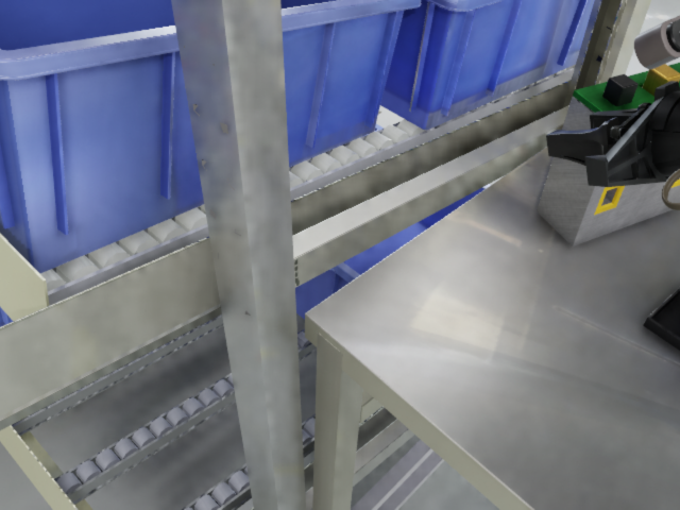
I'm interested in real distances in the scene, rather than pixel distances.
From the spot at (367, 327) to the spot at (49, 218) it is 11.8 inches.
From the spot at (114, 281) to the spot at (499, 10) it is 22.6 inches.
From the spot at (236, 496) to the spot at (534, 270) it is 23.2 inches.
